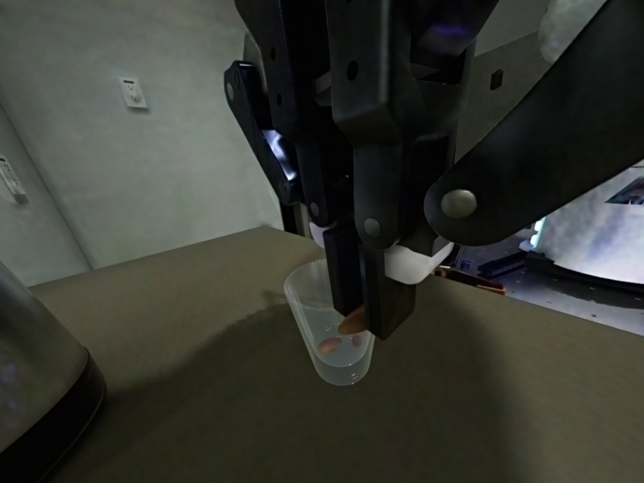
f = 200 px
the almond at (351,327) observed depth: 0.069 meters
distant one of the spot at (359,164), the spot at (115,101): the spot at (115,101)
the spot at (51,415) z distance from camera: 0.129 meters
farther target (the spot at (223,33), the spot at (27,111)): the spot at (223,33)
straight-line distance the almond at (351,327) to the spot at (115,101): 1.373 meters
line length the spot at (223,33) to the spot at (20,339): 1.545 meters
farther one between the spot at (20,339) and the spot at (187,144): the spot at (187,144)
